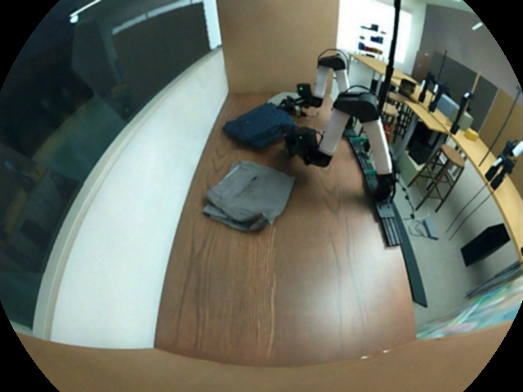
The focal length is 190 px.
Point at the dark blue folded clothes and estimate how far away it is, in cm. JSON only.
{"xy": [256, 126], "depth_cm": 86.9}
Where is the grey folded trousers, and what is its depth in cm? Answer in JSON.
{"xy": [265, 200], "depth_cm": 68.5}
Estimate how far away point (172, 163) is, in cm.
62.8
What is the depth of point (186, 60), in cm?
69.4
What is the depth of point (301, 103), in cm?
93.1
